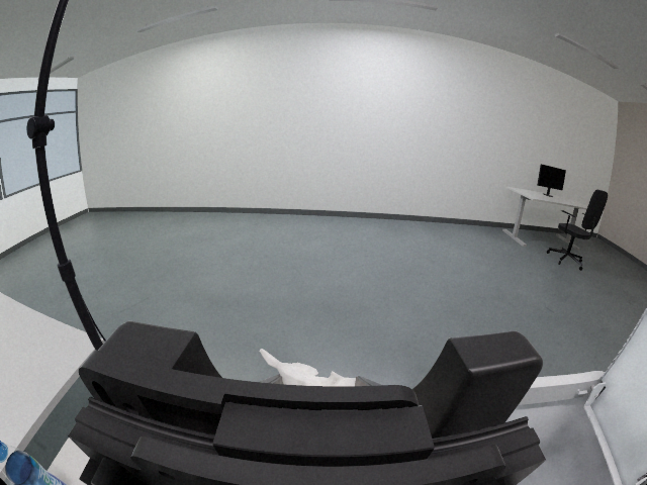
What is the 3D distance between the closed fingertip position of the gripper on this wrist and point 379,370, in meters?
1.582

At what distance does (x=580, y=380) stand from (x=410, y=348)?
1.636 metres

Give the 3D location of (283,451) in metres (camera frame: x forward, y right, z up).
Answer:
(0.028, -0.005, -0.026)

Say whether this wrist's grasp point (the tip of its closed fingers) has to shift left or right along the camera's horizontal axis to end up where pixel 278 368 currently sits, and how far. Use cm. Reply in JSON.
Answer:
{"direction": "left", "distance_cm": 2.2}

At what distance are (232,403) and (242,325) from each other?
6.595 ft

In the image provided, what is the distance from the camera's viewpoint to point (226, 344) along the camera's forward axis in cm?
169.1

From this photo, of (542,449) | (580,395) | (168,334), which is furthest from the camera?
(542,449)

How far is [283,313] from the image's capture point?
2.036 meters

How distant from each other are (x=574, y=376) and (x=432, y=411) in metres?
0.314

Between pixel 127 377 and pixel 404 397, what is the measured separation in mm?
43

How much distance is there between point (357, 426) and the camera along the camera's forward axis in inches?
1.26

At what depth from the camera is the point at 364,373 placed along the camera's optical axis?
151.2 centimetres

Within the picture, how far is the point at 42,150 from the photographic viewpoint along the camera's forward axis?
0.996 ft

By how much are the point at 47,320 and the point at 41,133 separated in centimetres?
79.8

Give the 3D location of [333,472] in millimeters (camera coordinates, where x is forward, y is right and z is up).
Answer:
(24, 1, -26)

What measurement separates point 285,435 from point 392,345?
1.885m

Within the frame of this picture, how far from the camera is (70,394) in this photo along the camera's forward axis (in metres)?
1.022

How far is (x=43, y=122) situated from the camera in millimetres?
285

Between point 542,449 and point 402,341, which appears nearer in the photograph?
point 542,449

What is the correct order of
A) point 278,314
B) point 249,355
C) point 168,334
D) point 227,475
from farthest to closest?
1. point 278,314
2. point 249,355
3. point 168,334
4. point 227,475

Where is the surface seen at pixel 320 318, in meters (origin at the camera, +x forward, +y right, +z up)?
(1.995, -0.019, -0.559)

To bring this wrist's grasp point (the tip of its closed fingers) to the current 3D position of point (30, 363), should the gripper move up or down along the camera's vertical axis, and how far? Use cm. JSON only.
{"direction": "down", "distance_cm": 29.4}

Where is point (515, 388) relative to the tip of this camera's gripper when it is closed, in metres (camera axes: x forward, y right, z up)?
(-0.104, 0.041, 0.050)

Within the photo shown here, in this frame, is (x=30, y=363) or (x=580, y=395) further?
(x=30, y=363)

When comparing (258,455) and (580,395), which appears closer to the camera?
(258,455)

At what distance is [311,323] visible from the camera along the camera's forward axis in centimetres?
193.9

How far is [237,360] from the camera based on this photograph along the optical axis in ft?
5.140
